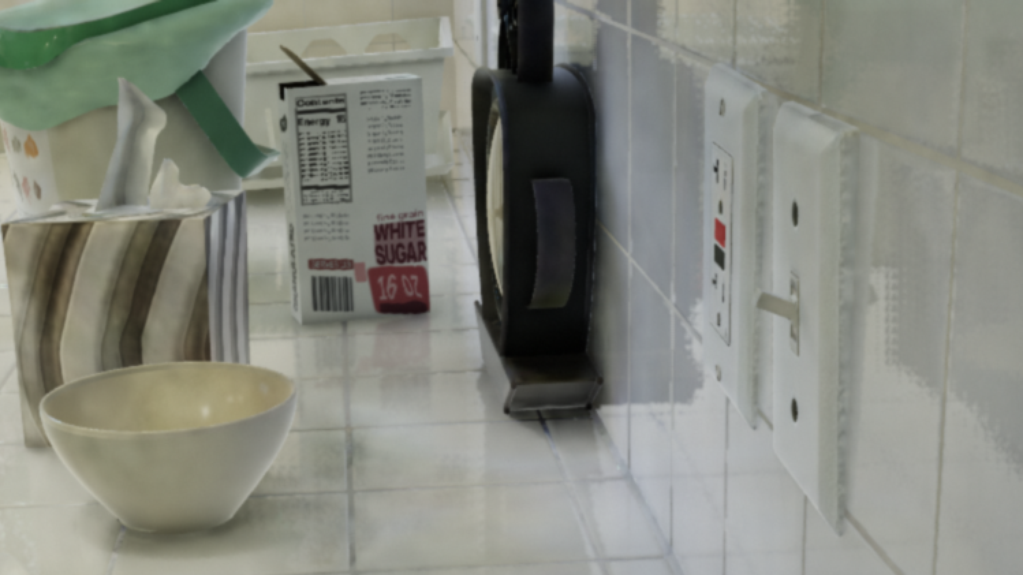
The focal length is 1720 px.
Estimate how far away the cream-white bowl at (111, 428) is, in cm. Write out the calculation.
Physical size: about 10.8 cm
Edges: (53, 447), (281, 447)
Size in pixels = 281 - 53 = 228 px
Distance from the camera = focal length * physical size / size in pixels = 1720 * 10.8 / 228 = 81.5 cm
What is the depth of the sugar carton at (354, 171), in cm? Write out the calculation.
Physical size: about 17.2 cm
Edges: (348, 77), (364, 319)
Size in pixels = sqrt((364 - 348)^2 + (319 - 77)^2) = 243 px
Distance from the camera = focal length * physical size / size in pixels = 1720 * 17.2 / 243 = 121.7 cm
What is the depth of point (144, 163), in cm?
98.6
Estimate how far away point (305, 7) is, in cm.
218.8
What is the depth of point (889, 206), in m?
0.442
